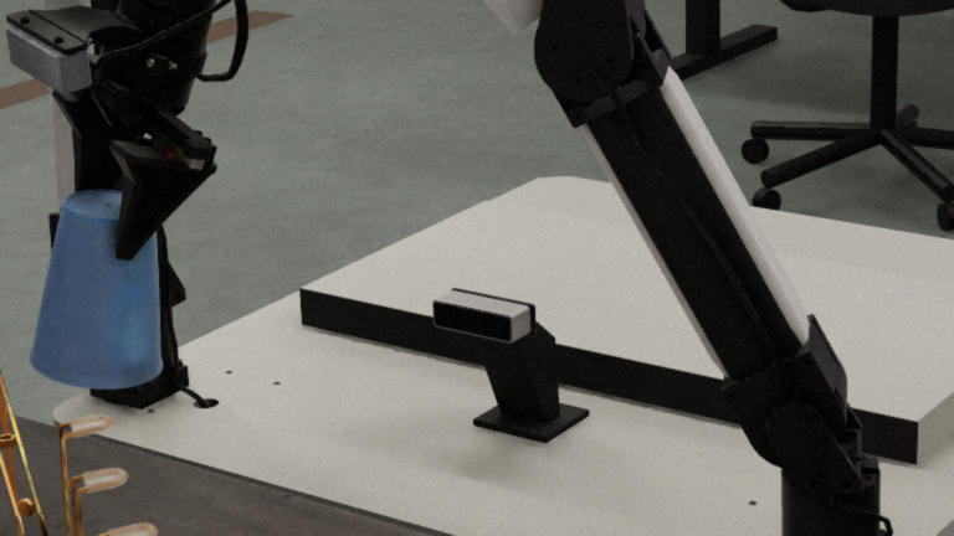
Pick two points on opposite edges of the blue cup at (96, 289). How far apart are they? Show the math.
Actual size ~ 12.4 cm
Edges: (96, 190), (96, 389)
Apparent size = 389 - 190 = 199 px
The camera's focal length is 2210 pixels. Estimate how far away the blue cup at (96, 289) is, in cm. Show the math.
Distance from the camera = focal length * actual size / apparent size = 2210 * 12.4 / 199 = 137.7 cm
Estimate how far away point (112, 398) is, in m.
1.709
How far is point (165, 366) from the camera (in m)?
1.707
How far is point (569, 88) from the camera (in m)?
1.268
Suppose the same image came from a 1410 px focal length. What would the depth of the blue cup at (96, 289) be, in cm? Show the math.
Distance from the camera = focal length * actual size / apparent size = 1410 * 12.4 / 199 = 87.9 cm
